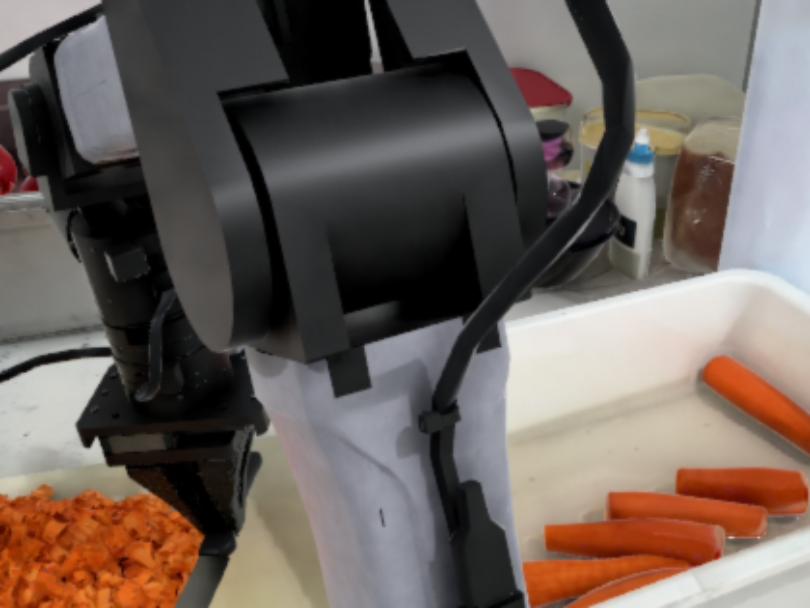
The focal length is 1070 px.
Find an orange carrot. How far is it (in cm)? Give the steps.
Position in the image: (795, 419)
Endpoints: (761, 430), (786, 393)
Apparent span = √((786 - 761)² + (430 - 393)²) = 45 px
Physical span ≈ 3.3 cm
Depth = focal length · physical span / apparent span = 1070 · 3.3 / 45 = 78.5 cm
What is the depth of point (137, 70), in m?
0.276
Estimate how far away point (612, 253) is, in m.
1.050
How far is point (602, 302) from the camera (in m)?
0.811
